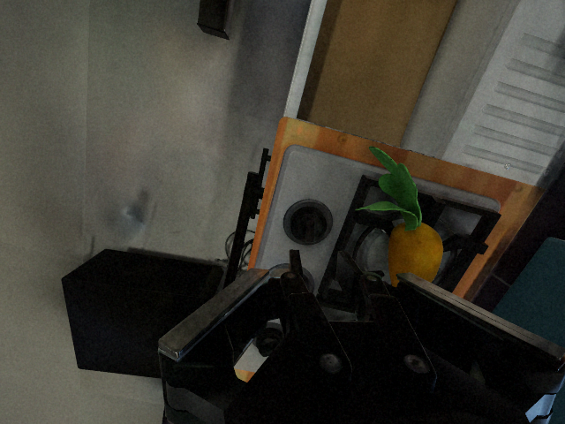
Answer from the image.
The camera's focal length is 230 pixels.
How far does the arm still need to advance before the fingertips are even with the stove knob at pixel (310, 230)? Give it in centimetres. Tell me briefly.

4.2 centimeters.

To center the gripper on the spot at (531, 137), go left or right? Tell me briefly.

It's right for the spot at (531, 137).

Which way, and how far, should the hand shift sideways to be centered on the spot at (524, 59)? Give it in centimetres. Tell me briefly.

Close to 18.0 centimeters to the right.

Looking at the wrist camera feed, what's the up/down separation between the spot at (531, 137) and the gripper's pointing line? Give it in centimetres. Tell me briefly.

The spot at (531, 137) is 9.3 centimeters up.

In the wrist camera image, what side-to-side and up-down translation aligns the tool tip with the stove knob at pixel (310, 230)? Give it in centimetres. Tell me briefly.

About 0.1 centimeters to the left and 1.1 centimeters up.

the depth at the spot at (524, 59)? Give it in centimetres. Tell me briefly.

The camera is 19.4 centimeters from the spot at (524, 59).

